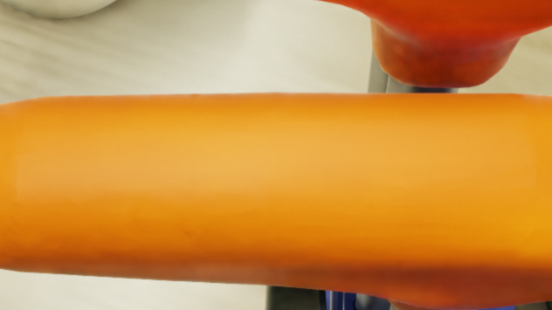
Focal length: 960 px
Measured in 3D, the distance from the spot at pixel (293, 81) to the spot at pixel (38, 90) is 0.083 meters.
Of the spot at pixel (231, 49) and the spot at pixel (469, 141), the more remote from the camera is the spot at pixel (231, 49).
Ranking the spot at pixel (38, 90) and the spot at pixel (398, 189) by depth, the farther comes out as the spot at pixel (38, 90).
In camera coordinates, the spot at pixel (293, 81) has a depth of 0.314 meters.
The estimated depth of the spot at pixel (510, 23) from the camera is 0.084 meters.
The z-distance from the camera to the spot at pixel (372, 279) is 0.088 meters.
